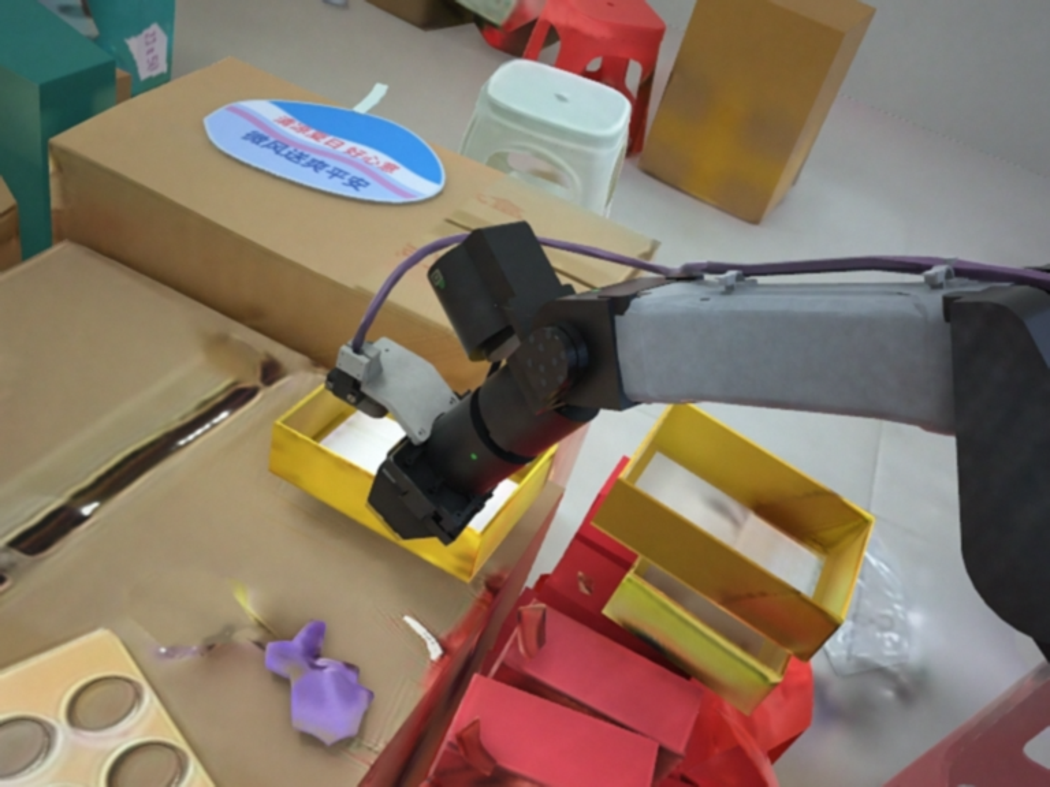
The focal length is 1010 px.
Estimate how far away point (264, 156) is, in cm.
99.2
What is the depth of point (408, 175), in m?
1.037
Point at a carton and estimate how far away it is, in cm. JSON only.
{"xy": [748, 129], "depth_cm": 207.2}
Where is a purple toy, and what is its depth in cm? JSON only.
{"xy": [335, 709], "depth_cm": 64.0}
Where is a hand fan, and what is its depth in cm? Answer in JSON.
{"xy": [360, 152], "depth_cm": 104.9}
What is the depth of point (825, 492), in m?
0.753
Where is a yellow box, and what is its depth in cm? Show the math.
Location: (745, 495)
Opposite edges: (633, 455), (851, 597)
Span in pixels = sqrt((851 - 633)^2 + (597 - 455)^2) = 260 px
True span: about 18.9 cm
Depth = focal length * true span / span in pixels = 1010 * 18.9 / 260 = 73.4 cm
